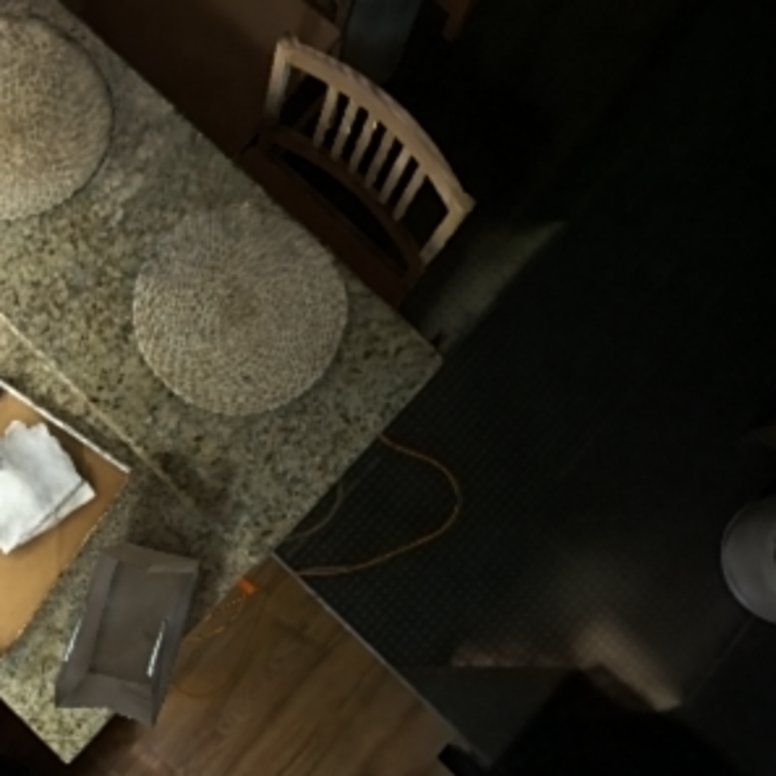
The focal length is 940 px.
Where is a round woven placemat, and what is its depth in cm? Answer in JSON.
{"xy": [218, 275], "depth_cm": 168.3}
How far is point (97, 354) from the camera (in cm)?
164.3
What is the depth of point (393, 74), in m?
2.842
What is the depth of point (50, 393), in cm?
173.9
